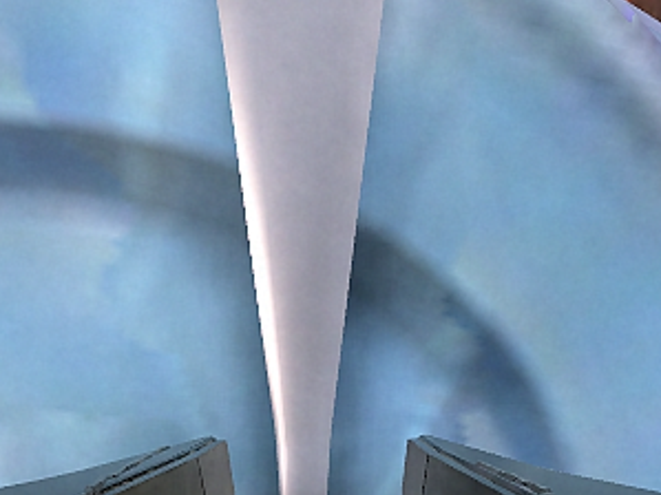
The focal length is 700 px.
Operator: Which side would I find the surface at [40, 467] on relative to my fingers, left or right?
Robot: Left.
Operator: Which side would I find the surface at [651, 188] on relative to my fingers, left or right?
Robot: Right.
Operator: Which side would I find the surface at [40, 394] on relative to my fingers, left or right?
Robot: Left.
